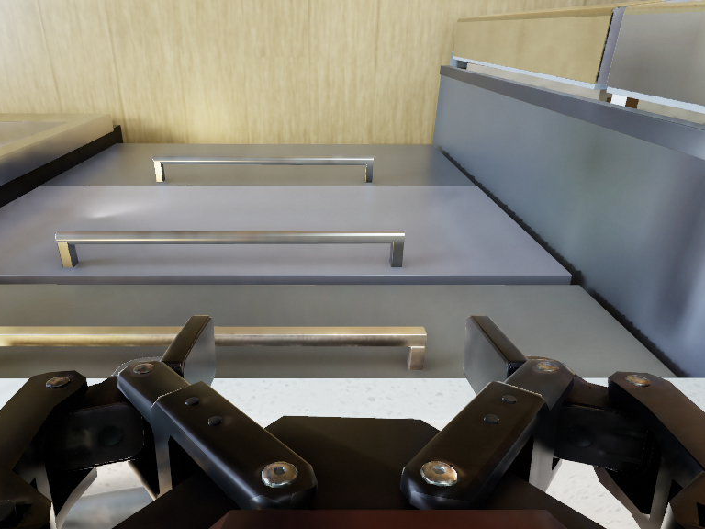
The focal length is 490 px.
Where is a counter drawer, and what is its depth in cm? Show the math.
Pixel: (315, 170)
Opposite edges: (78, 164), (454, 164)
Size in pixels = 454 - 78 = 376 px
Physical size ≈ 65.8 cm
Distance from the camera = focal length × physical size / size in pixels = 490 × 65.8 / 376 = 85.8 cm
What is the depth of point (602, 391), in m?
0.120
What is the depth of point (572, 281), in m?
0.499
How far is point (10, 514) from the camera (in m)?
0.074
